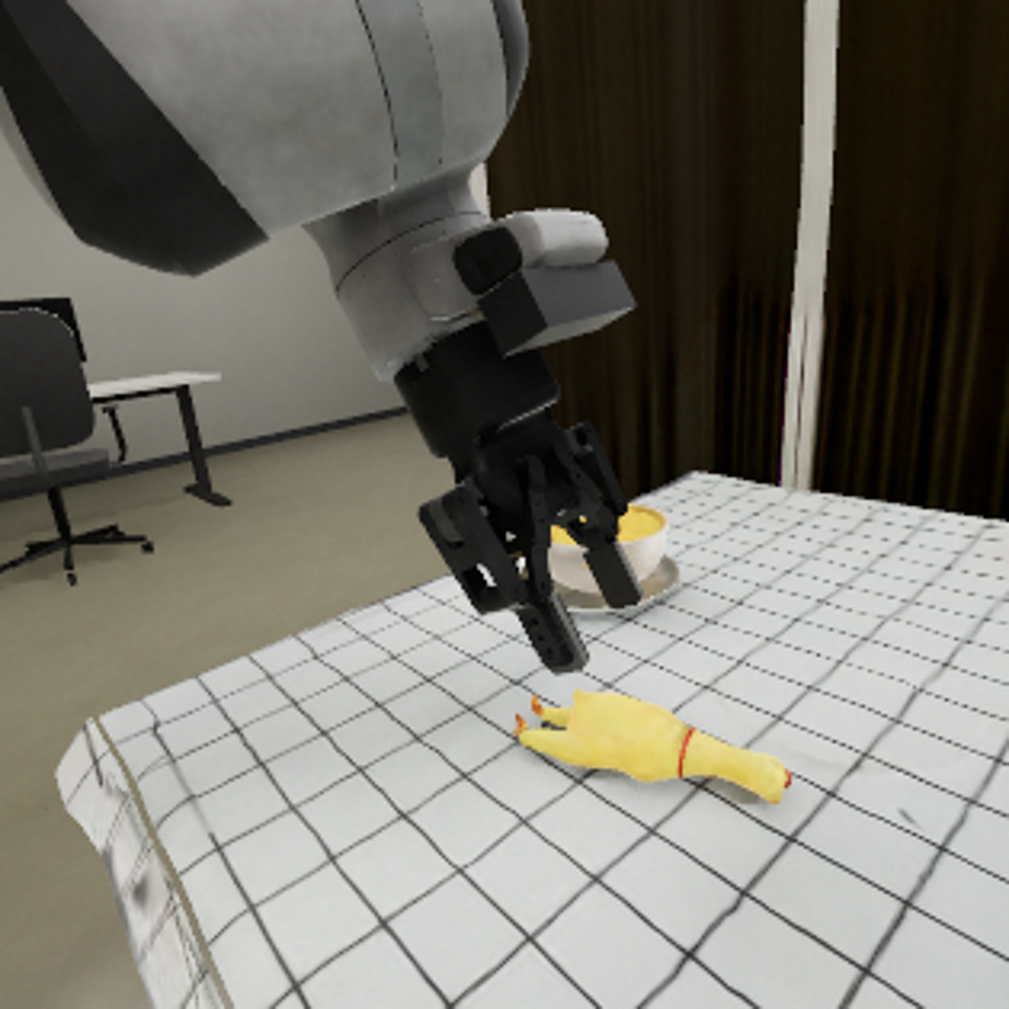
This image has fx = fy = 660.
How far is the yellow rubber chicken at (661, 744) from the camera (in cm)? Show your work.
Physical size: about 13.7 cm
Opposite edges: (538, 716), (790, 774)
Size in the image = sqrt((790 - 538)^2 + (774 - 716)^2) = 259 px
Depth = focal length * physical size / size in the image = 660 * 13.7 / 259 = 34.9 cm
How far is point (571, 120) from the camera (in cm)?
87.9
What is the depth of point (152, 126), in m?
0.191
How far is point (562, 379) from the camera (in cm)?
98.2
